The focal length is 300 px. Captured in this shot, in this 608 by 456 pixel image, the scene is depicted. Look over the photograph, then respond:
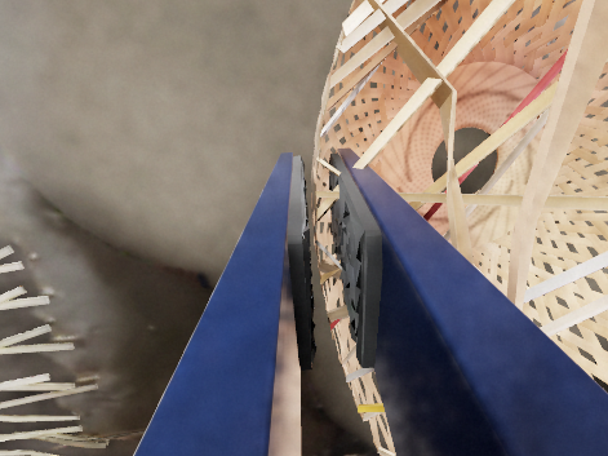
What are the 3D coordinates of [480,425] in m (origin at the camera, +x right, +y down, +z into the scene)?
(0.010, 0.012, 0.018)

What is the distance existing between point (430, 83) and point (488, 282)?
0.046m

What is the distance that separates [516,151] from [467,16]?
0.375ft

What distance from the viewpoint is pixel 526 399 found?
0.057ft

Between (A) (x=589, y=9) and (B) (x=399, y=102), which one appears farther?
(B) (x=399, y=102)

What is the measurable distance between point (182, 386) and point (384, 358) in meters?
0.031

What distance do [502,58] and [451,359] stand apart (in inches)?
7.35

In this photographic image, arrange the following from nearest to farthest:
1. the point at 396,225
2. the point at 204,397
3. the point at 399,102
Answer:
the point at 204,397, the point at 396,225, the point at 399,102

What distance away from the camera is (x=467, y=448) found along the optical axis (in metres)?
0.020

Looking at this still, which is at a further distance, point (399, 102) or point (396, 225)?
point (399, 102)

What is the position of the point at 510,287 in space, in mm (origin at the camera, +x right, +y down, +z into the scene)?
(22, 6, 33)

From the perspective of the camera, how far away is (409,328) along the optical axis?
0.098ft

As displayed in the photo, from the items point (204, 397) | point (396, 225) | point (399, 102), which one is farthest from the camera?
point (399, 102)

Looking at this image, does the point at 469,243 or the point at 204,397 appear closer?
the point at 204,397

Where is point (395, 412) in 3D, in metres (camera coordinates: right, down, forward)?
(0.011, 0.023, 0.037)

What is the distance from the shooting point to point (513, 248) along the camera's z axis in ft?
0.104

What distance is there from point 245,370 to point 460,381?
1.4cm

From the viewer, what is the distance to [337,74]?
61 mm

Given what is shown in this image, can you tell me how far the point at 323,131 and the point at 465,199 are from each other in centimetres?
3.0

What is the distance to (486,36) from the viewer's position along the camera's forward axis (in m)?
0.149

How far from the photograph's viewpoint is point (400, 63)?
14.2 centimetres

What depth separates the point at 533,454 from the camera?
0.015 meters

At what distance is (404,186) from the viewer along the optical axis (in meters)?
0.174
